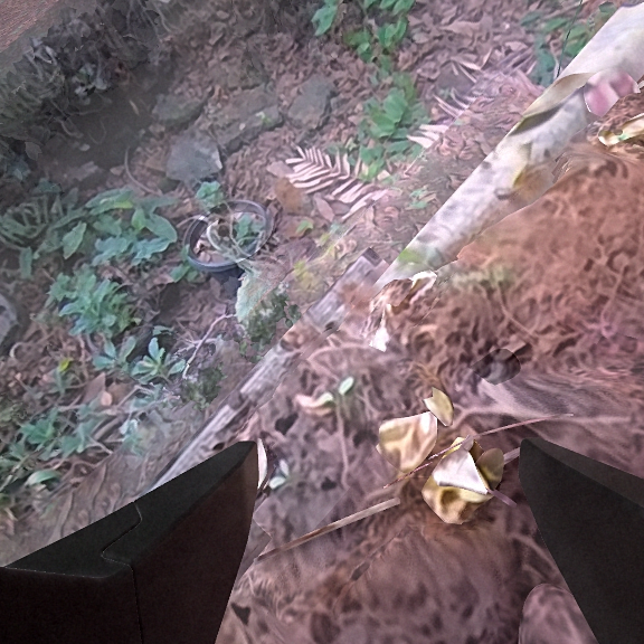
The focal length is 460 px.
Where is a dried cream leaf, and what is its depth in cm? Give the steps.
Position in the image: (400, 446)
Opposite edges: (376, 449), (437, 438)
Apparent size = sqrt((437 - 376)**2 + (449 - 438)**2) = 62 px
True size ~ 3.4 cm
Depth = focal length * true size / apparent size = 460 * 3.4 / 62 = 25.2 cm
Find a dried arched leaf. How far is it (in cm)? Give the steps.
Position in the image: (387, 327)
Opposite edges: (371, 345), (427, 270)
Apparent size = sqrt((427 - 371)**2 + (345 - 270)**2) = 94 px
True size ~ 6.1 cm
Depth = focal length * true size / apparent size = 460 * 6.1 / 94 = 29.9 cm
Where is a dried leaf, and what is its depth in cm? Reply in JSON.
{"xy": [443, 414], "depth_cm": 25.1}
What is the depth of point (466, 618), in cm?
16.7
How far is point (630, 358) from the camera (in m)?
0.23
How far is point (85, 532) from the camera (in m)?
0.06
